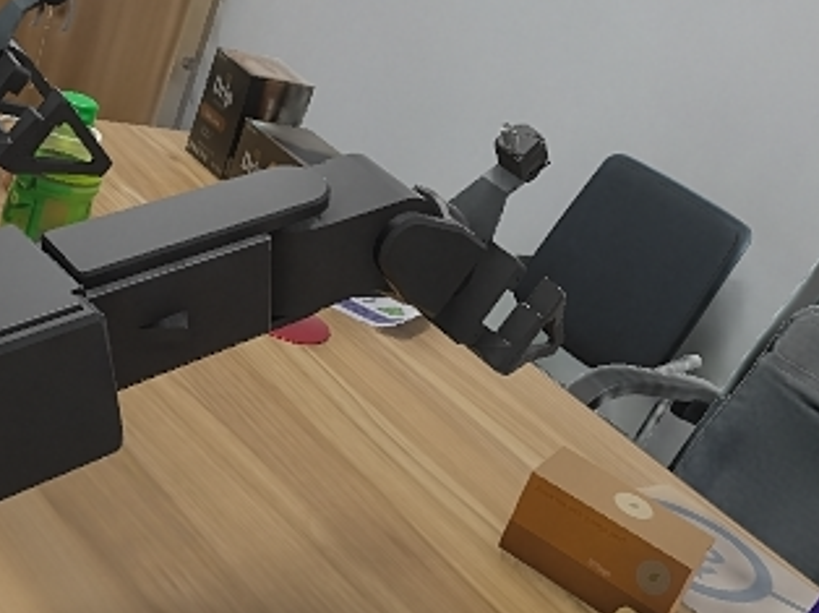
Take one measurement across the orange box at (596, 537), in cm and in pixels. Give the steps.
Real size ~ 15.3 cm
Opposite edges: (521, 492), (685, 592)
Size in pixels = sqrt((685 - 521)**2 + (592 - 492)**2) = 192 px
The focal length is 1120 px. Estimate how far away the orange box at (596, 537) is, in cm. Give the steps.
Depth = focal length * real size / size in pixels = 1120 * 15.3 / 192 = 89.2 cm
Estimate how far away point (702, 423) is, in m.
1.85
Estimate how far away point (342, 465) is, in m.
0.95
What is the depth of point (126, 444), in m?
0.85
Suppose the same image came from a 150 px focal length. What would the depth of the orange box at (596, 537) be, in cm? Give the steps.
Depth = focal length * real size / size in pixels = 150 * 15.3 / 192 = 12.0 cm
